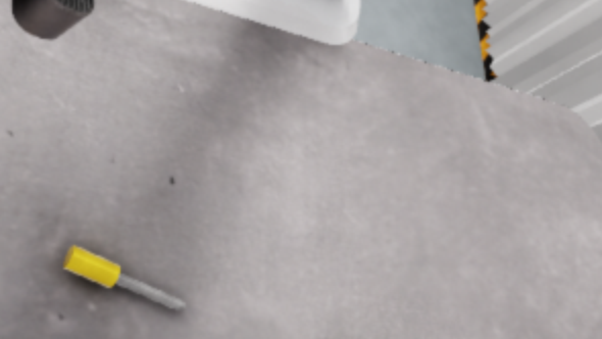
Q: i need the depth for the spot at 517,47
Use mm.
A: Estimated at 1905 millimeters.
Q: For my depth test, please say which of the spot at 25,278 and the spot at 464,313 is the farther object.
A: The spot at 464,313, by depth.
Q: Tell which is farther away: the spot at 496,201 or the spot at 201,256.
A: the spot at 496,201
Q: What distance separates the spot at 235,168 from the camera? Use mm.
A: Maybe 499 millimeters.
